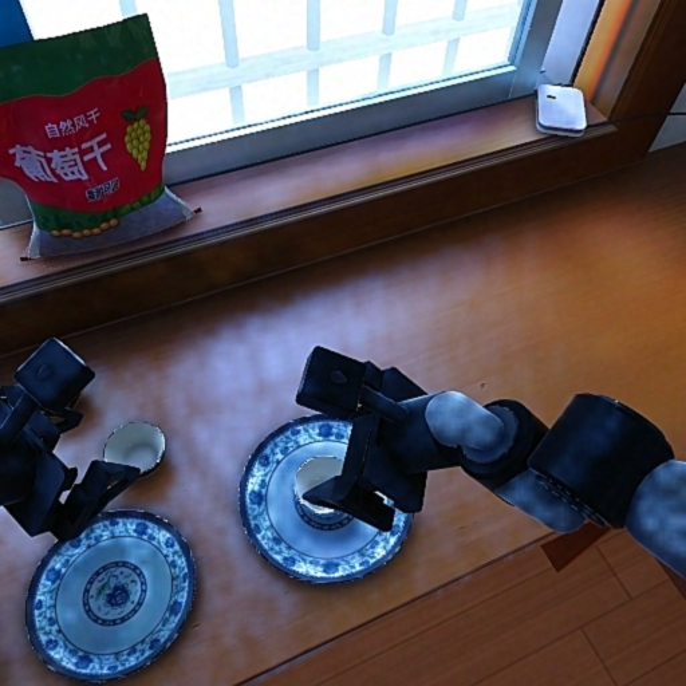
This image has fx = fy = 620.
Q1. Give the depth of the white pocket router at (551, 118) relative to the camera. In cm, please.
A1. 85.0

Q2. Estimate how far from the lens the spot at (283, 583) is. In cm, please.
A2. 59.6

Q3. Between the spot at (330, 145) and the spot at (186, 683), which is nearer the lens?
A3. spot at (186, 683)

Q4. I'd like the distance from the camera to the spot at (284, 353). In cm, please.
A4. 74.7

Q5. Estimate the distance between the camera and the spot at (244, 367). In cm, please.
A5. 73.3

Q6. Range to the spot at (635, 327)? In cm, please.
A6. 79.1

